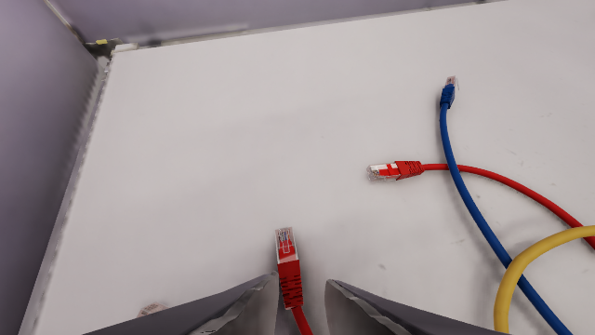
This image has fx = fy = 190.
estimated depth of the yellow ethernet cable near (502, 318):
0.097 m
depth order the red ethernet cable near (496, 177) vs the blue ethernet cable near (505, 261) - farther:
the red ethernet cable
the point at (128, 44) depth estimate:
0.270 m
depth at the point at (47, 20):
0.219 m
